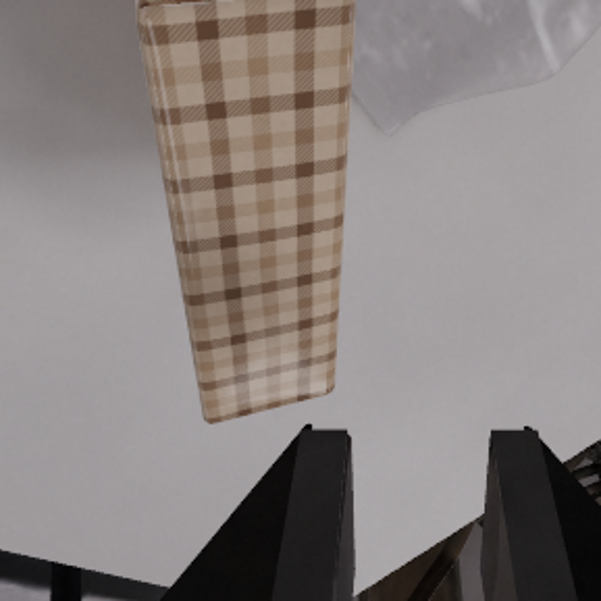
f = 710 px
<question>is the bigger plaid box seen at <260, 192> closer than 22 cm to the camera
(yes/no)</question>
<answer>Yes</answer>
<question>is the surface at <244, 373> closer than 9 cm to the camera
(yes/no)</question>
<answer>No</answer>
<question>is the surface at <577, 333> closer than 60 cm to the camera
(yes/no)</question>
<answer>Yes</answer>
<question>is the surface at <169, 302> closer than 50 cm to the camera
(yes/no)</question>
<answer>Yes</answer>
